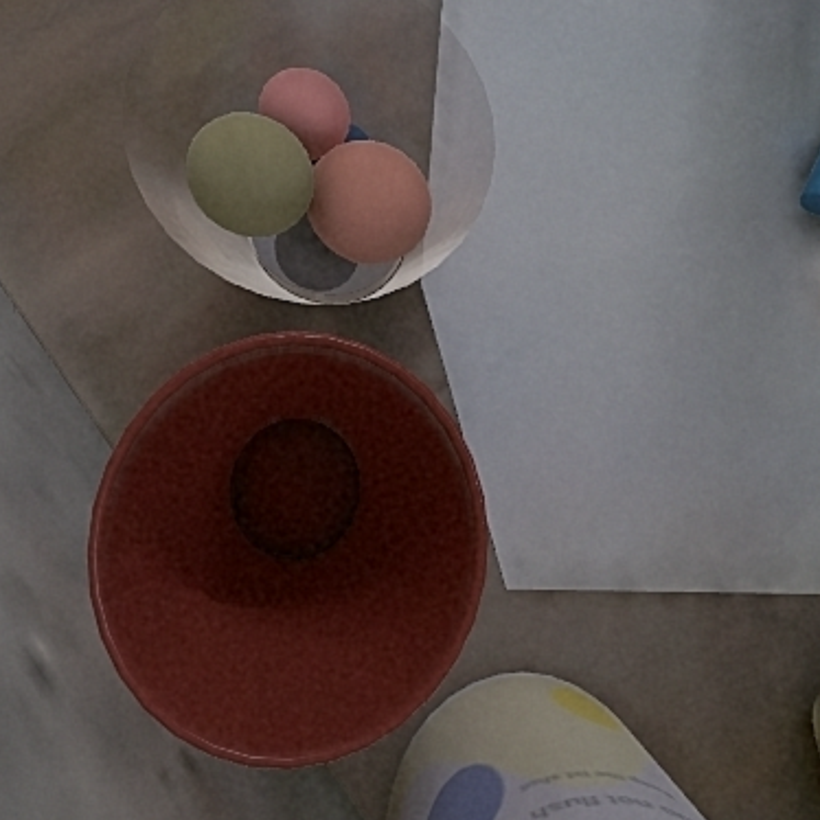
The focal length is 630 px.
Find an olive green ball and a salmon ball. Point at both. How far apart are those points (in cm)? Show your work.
Olive green ball: at (253, 154), depth ≈ 17.0 cm
Salmon ball: at (371, 180), depth ≈ 18.3 cm
Offset in the image plane ≈ 3.2 cm
Depth offset = 18.3 − 17.0 = 1.3 cm
Distance = √(offset in the image plane² + depth offset²) = √(3.2² + 1.3²) = 3.5 cm
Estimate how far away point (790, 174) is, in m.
0.27
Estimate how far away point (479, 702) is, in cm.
23.0
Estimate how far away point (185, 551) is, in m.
0.17
